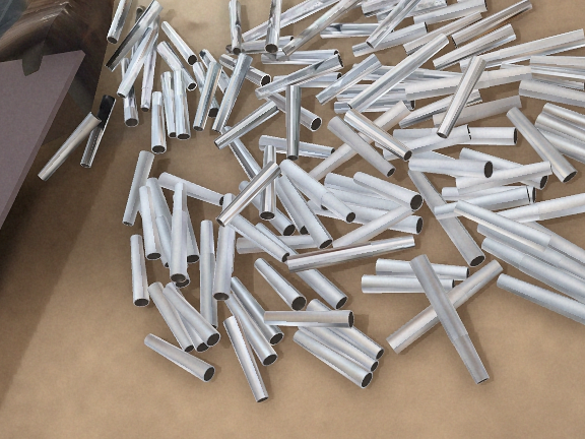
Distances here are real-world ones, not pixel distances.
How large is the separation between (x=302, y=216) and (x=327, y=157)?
4.2 cm

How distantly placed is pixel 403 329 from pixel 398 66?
14.0cm

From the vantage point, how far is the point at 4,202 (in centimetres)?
45.0

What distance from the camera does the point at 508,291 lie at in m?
0.383

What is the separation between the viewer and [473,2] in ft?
1.491

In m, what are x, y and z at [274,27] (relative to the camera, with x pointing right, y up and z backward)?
(-0.010, 0.108, -0.490)

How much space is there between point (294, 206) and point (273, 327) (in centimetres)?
6.1

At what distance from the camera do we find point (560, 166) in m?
0.393

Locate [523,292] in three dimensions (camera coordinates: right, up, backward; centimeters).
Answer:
(9.9, -3.1, -37.6)

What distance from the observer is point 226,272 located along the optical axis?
0.423 m

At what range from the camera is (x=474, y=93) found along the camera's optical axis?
0.430 meters

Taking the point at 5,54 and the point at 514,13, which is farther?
the point at 5,54

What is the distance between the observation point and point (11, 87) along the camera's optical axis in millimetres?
489

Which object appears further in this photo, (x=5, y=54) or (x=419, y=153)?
(x=5, y=54)

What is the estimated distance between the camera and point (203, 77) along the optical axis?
0.504 metres

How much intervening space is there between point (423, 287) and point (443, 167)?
5.9 cm

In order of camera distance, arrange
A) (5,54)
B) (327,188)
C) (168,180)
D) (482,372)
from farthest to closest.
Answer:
1. (5,54)
2. (168,180)
3. (327,188)
4. (482,372)

